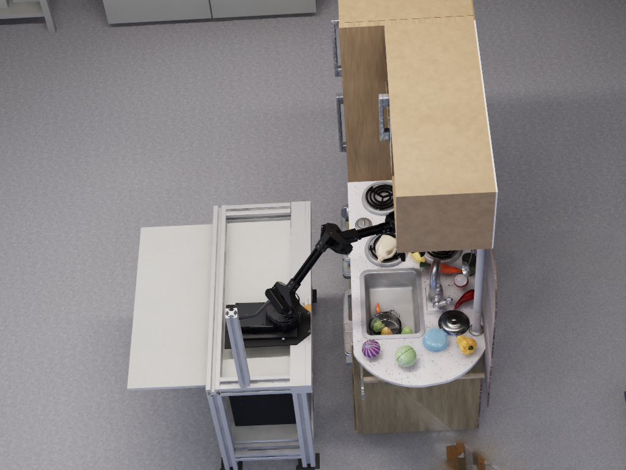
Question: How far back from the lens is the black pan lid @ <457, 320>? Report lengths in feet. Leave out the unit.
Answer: 12.8

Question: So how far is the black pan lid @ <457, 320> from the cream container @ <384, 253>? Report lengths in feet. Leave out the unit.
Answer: 1.0

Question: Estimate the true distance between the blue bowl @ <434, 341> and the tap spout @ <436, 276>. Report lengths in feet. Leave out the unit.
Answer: 0.7

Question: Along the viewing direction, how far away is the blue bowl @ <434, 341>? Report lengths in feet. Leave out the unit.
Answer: 12.6

